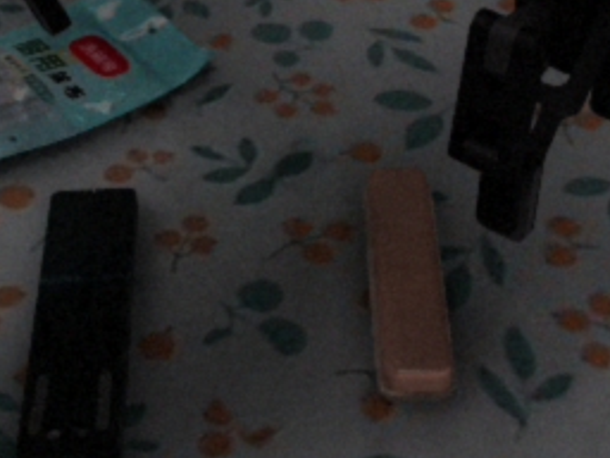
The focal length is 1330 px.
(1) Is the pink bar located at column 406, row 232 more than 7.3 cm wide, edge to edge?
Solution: no
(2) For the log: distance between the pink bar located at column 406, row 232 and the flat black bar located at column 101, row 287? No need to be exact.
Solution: approximately 21 cm
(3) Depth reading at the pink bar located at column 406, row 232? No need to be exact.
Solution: approximately 90 cm
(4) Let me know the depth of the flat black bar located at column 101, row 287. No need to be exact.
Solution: approximately 88 cm
